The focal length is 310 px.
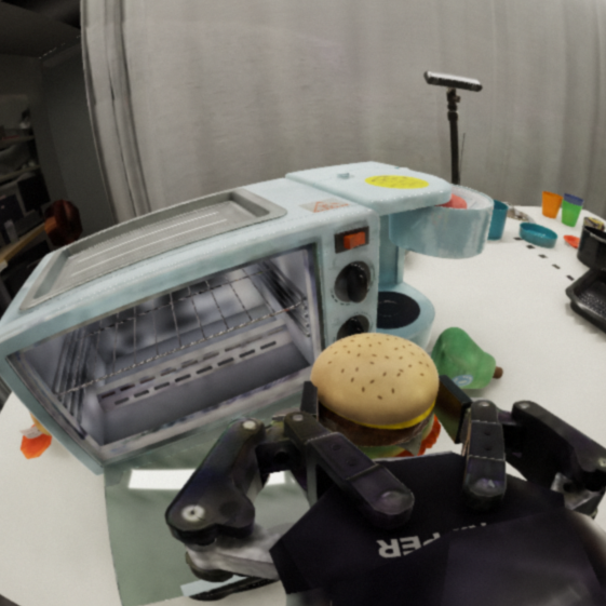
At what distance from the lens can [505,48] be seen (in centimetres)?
77.5

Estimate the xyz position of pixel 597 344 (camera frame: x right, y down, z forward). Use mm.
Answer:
(461, 58, 324)

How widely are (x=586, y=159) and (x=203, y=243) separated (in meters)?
1.95

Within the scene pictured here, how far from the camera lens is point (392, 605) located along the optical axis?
0.03 m

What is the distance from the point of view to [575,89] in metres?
0.84

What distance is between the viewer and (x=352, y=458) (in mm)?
80

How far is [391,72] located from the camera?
87.1cm

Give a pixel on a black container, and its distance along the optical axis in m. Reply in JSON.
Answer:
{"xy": [589, 246], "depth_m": 0.486}

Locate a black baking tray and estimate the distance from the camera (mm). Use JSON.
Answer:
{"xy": [590, 301], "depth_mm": 405}

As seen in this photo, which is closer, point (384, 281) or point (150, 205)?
point (384, 281)

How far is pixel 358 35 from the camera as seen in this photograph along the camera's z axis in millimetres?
785

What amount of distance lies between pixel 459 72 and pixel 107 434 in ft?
4.75

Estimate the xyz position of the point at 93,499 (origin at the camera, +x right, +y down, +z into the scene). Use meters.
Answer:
(-0.226, 0.206, 0.229)

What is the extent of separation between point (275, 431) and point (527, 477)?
0.11m

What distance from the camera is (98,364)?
32.7 cm

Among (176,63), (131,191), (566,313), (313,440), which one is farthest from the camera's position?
(131,191)

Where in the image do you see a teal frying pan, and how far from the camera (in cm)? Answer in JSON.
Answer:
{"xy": [540, 238], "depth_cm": 59.4}

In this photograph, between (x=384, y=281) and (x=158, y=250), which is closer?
(x=158, y=250)

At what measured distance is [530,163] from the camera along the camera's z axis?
1083mm

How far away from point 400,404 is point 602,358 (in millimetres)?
440
